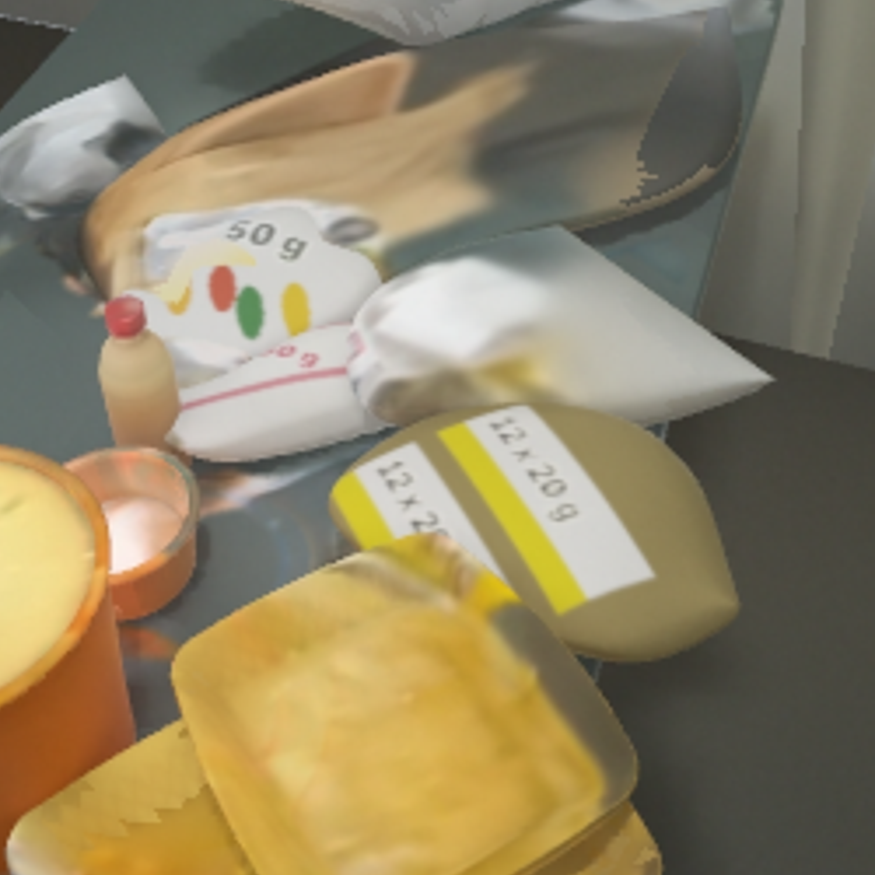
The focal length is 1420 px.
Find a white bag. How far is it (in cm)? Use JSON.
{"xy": [411, 369], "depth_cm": 103.1}
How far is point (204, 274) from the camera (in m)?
1.15
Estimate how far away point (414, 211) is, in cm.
117.8
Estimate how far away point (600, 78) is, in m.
1.30
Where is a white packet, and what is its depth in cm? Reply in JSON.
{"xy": [295, 383], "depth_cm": 105.6}
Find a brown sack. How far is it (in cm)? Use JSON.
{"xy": [600, 152], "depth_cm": 122.1}
